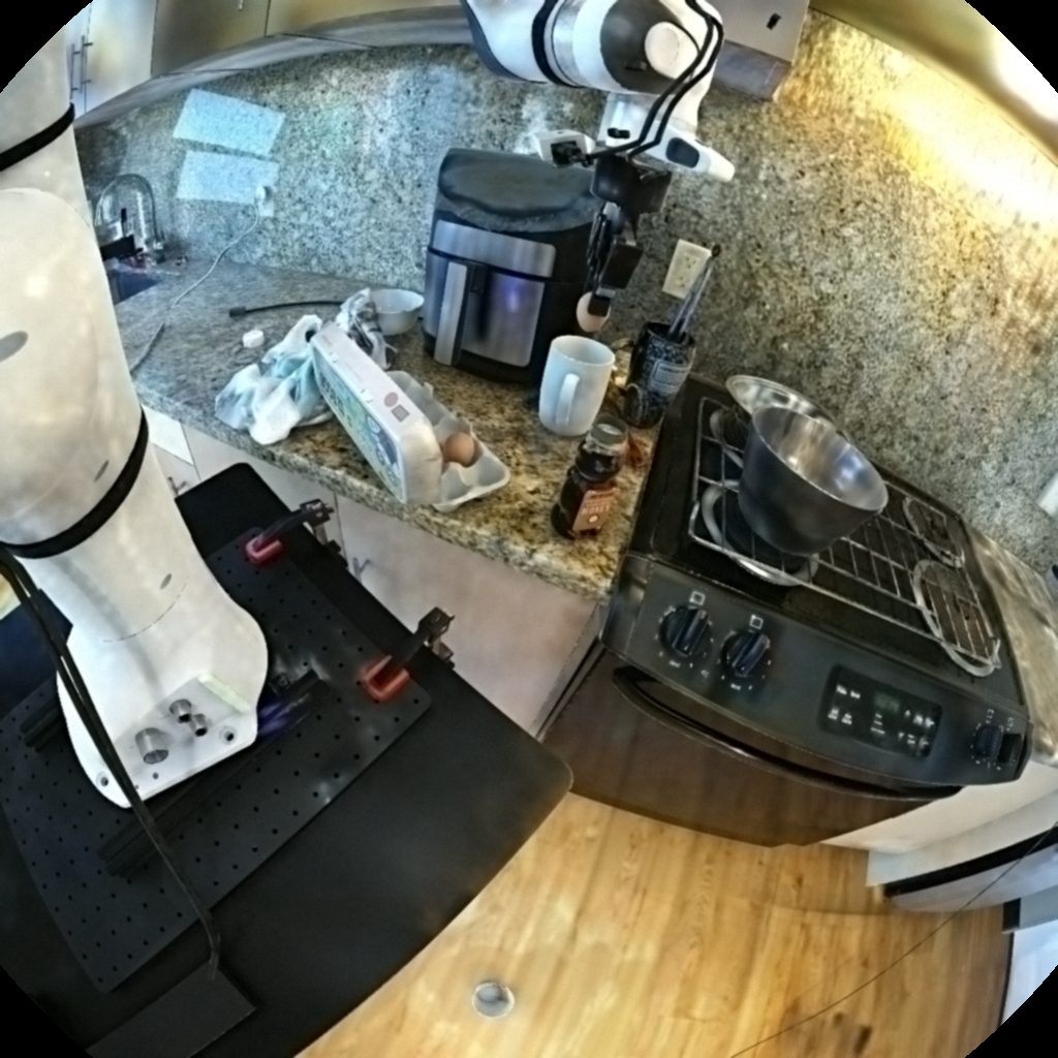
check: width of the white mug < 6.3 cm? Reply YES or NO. NO
